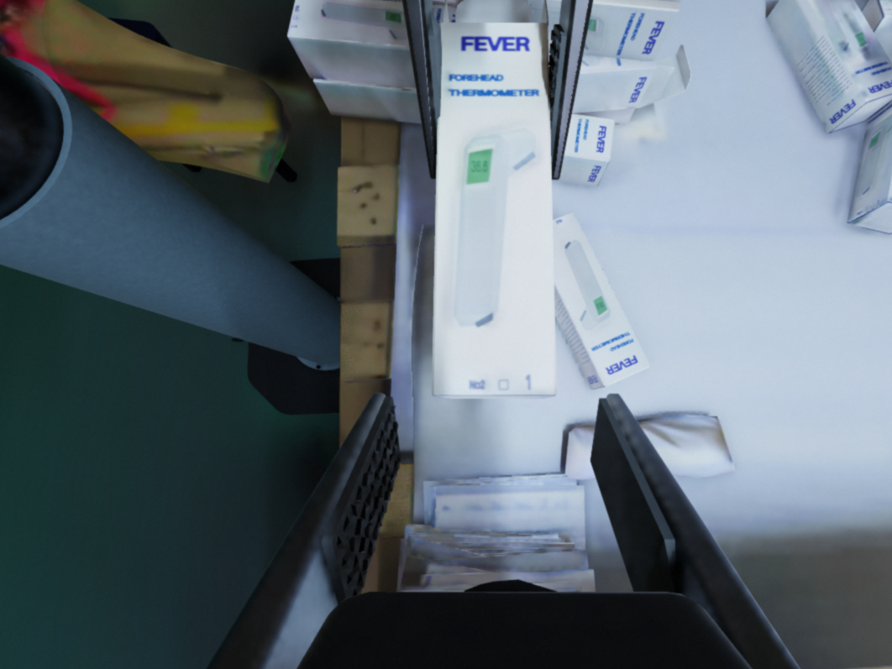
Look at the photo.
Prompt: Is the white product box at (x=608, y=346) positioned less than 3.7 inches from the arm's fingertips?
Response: No.

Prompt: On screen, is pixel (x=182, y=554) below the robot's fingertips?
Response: Yes.

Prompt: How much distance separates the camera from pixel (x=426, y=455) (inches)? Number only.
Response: 14.1

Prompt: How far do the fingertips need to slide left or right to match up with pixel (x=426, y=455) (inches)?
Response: left by 2.4

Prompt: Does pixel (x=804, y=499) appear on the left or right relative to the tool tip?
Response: right

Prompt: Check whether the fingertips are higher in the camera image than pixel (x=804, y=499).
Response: Yes.

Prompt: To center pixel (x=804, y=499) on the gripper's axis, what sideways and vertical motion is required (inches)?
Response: right by 11.4; down by 8.1

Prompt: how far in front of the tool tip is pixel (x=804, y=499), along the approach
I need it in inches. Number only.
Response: 6.5

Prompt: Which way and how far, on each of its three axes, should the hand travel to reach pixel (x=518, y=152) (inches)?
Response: right by 0.4; up by 3.1; forward by 2.9

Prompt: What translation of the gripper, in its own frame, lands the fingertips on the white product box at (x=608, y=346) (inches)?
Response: right by 3.9; down by 2.7; forward by 8.0

